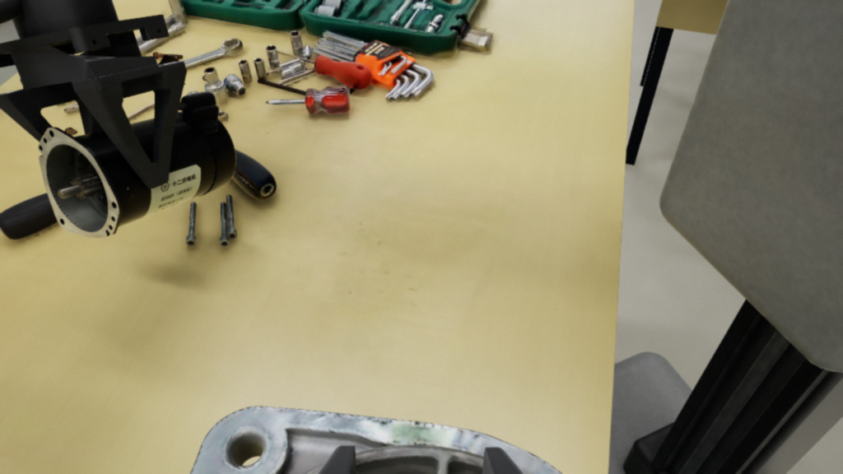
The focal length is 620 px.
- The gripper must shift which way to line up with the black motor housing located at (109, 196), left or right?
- Left
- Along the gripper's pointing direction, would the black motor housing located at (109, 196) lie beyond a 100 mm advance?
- Yes
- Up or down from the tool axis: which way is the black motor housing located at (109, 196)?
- Down
